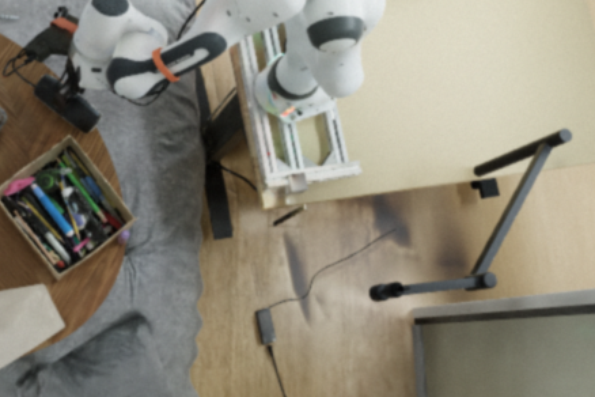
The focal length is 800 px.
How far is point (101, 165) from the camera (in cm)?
183.1
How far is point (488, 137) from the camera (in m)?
2.332
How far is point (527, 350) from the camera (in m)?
2.284
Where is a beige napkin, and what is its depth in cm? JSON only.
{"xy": [34, 316], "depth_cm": 171.6}
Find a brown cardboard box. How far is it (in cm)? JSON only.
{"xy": [99, 180], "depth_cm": 176.2}
